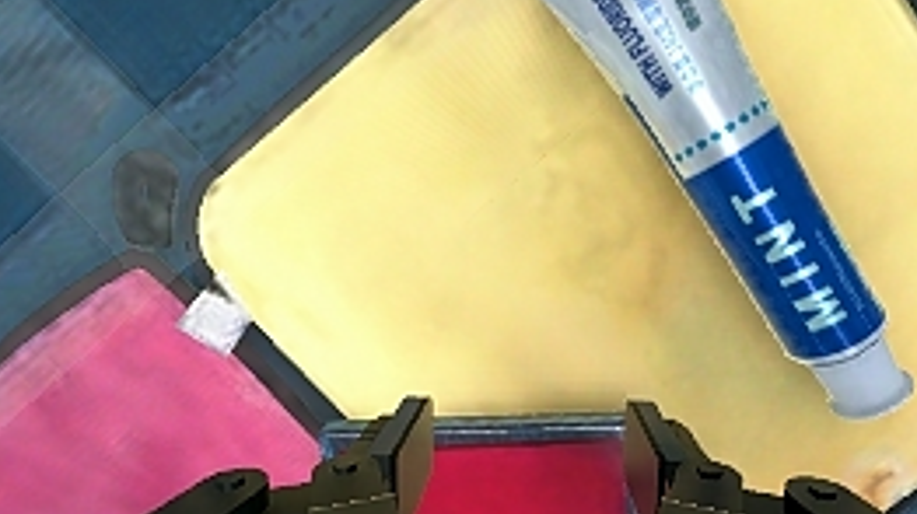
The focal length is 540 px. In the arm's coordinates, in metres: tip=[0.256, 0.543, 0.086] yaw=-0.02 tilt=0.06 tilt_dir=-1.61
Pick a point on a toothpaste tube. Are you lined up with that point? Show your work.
Toothpaste tube: at (691, 103)
Where the gripper would land: (530, 342)
Offset right in the image ≈ 0.051 m
Offset up in the image ≈ 0.093 m
Image right, in the arm's axes = (cos(yaw), sin(yaw)) = (cos(-0.02), sin(-0.02)) = (1.000, -0.020)
Image up, in the arm's axes = (-sin(yaw), cos(yaw)) = (0.020, 1.000)
Move = offset right × image right + offset up × image up = 0.051 × (1.000, -0.020) + 0.093 × (0.020, 1.000) = (0.053, 0.092) m
Target = tip + move = (0.256, 0.543) + (0.053, 0.092) = (0.309, 0.635) m
Length of the move = √(0.053² + 0.092²) = 0.106 m
Lined up (within 0.02 m)? 0.106 ≥ 0.02, so no
